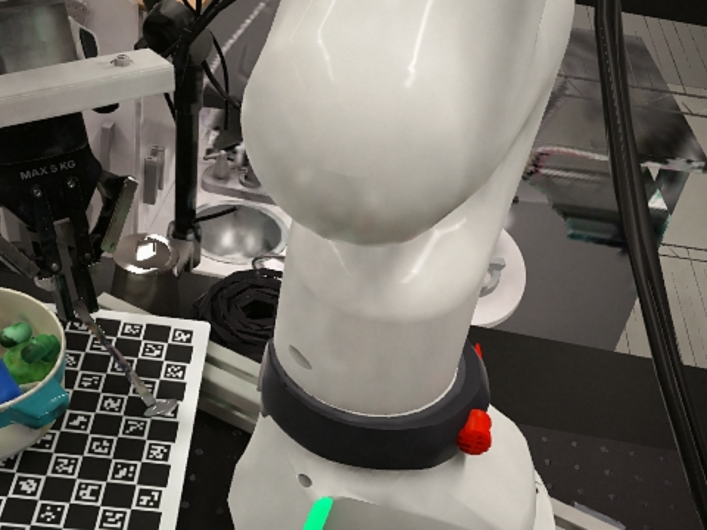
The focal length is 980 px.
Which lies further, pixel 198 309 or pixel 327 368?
pixel 198 309

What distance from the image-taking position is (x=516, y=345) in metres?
0.934

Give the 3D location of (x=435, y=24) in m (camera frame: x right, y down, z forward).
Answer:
(0.030, -0.088, 0.357)

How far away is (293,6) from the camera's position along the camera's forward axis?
37.6cm

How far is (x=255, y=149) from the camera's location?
385mm

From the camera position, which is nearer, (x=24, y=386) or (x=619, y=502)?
(x=24, y=386)

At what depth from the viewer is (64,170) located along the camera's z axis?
724 millimetres

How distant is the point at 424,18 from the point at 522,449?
35.8 cm

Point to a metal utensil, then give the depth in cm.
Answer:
[80, 309], 74.9 cm

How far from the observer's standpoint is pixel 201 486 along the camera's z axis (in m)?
0.727

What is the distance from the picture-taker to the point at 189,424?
0.711 m

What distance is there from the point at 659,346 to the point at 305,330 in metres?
0.262

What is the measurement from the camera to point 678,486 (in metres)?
0.810

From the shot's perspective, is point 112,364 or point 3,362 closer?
point 3,362

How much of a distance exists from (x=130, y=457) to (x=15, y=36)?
0.299 metres

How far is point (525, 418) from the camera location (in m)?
0.860

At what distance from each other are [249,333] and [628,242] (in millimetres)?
581

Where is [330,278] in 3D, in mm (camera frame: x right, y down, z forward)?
(-12, 7, 499)
